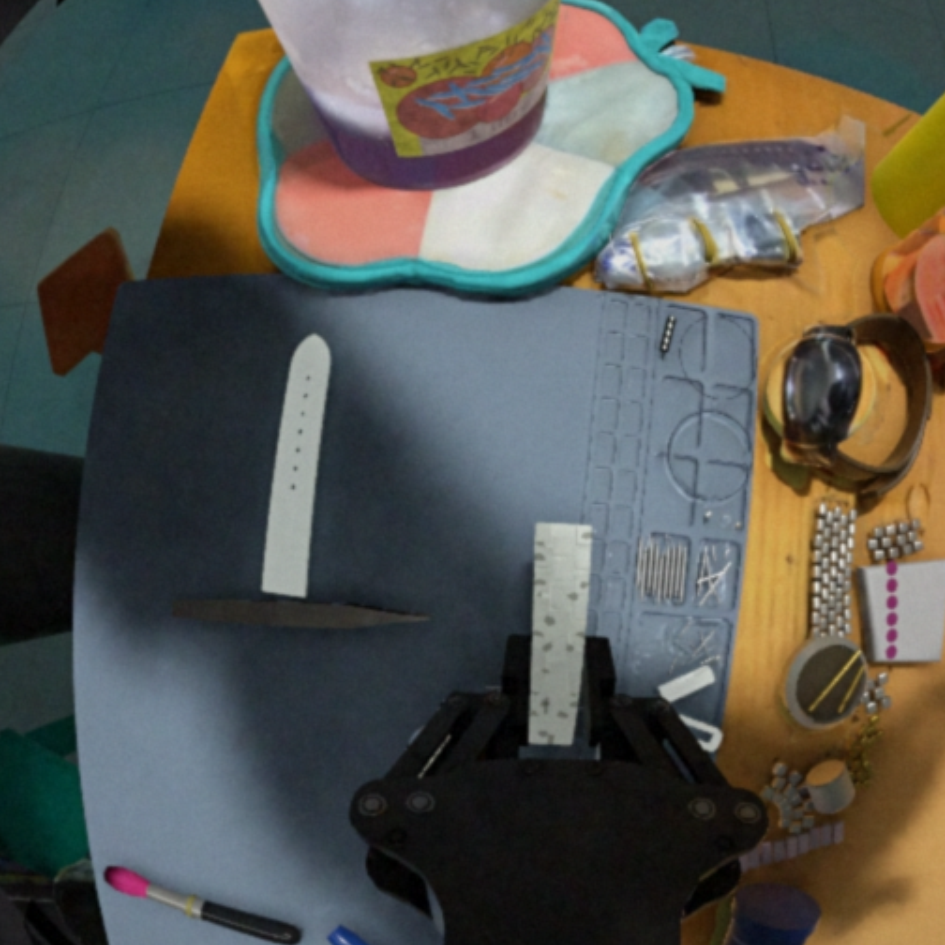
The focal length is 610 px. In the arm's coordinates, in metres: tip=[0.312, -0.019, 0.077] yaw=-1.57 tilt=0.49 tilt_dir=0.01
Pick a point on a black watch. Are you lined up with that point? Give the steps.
Black watch: at (807, 372)
Spot straight below the gripper: (553, 635)
Offset right in the image ~ 0.087 m
Offset up in the image ~ 0.102 m
Image right, in the arm's axes = (cos(yaw), sin(yaw)) = (cos(-1.57), sin(-1.57)) = (0.001, -1.000)
Image up, in the arm's axes = (-sin(yaw), cos(yaw)) = (1.000, 0.001)
Move = offset right * image right + offset up * image up = 0.087 * (0.001, -1.000) + 0.102 * (1.000, 0.001) = (0.102, -0.087) m
New position = tip + move = (0.312, -0.019) + (0.102, -0.087) = (0.414, -0.106) m
Distance to move = sqrt(0.102**2 + (-0.087)**2) = 0.134 m
Lined up (within 0.02 m)? 0.134 >= 0.02, so no
